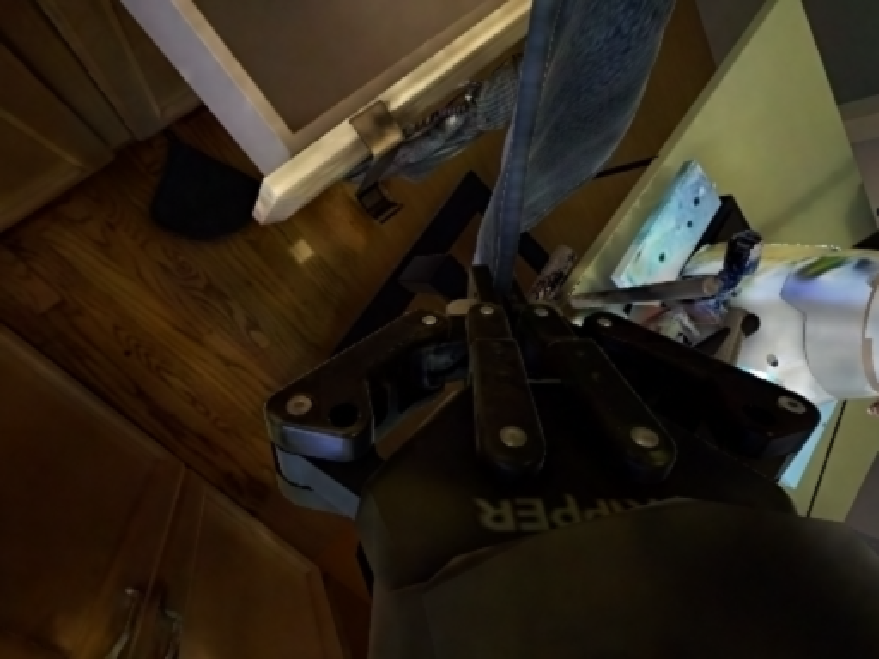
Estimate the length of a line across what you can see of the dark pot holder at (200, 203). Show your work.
Actual size ~ 19.2 cm
Opposite edges: (174, 234), (217, 159)
Size in pixels = sqrt((217 - 174)**2 + (234 - 159)**2) = 86 px
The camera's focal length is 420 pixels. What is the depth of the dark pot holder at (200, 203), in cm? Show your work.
Distance = focal length * actual size / size in pixels = 420 * 19.2 / 86 = 93.8 cm
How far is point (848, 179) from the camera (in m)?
0.619
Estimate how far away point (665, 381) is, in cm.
11.4
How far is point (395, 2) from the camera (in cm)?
34.9
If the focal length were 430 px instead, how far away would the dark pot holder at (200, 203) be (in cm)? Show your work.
Distance = focal length * actual size / size in pixels = 430 * 19.2 / 86 = 96.0 cm
